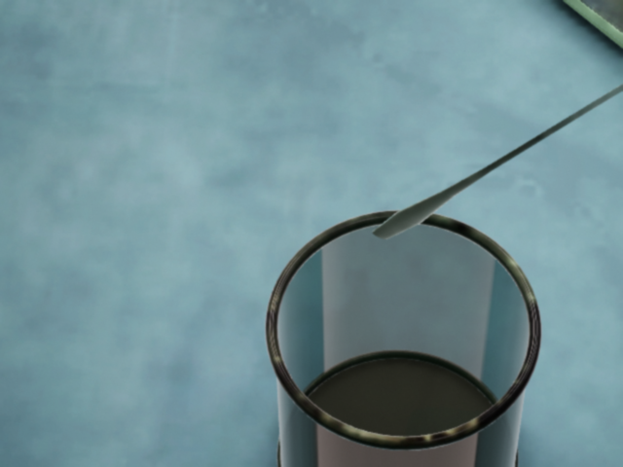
Is the long thin utensil at x=410, y=214 nearer than 100 centimeters to the camera or not?
=> Yes
In this image, is the surface at x=178, y=224 over 50 centimeters away from the camera?
=> Yes
Measure the long thin utensil at x=410, y=214 to the surface at x=435, y=443, straight line. (Unit: cm) Leave out the unit.
=> 7.2
How much distance separates the camera from the surface at x=114, y=380? (Unit: cm) Leave out the unit.
=> 89.4
Please give distance of the surface at x=176, y=412 from the surface at x=243, y=406. (Unit: cm) Leave out the unit.
=> 2.4
Let me know the depth of the surface at x=243, y=406. (Unit: cm) Leave out the unit.
=> 88.7
Please tell me whether the surface at x=376, y=175 or the surface at x=435, y=443 is farther from the camera.
=> surface at x=376, y=175
For this image, determine the depth of the surface at x=96, y=357. (Unit: cm) Leave out the unit.
=> 89.9
